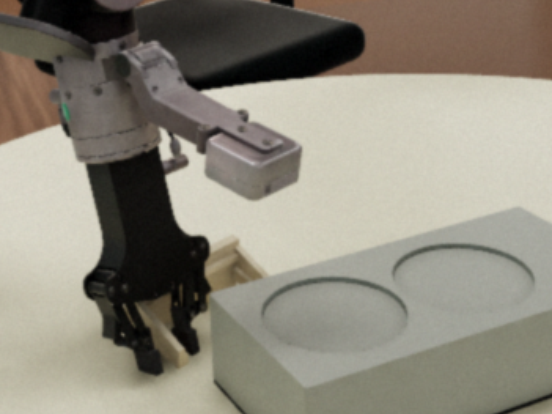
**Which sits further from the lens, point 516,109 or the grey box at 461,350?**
The farther one is point 516,109.

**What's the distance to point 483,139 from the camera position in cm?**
Roughly 113.8 centimetres from the viewpoint.

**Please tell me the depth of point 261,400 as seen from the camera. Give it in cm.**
It's about 71.6 centimetres away.

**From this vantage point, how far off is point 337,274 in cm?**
77.1 centimetres or so.

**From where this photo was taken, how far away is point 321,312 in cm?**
Close to 73.6 centimetres.

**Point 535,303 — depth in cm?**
Point 535,303 sits about 73.7 centimetres away.

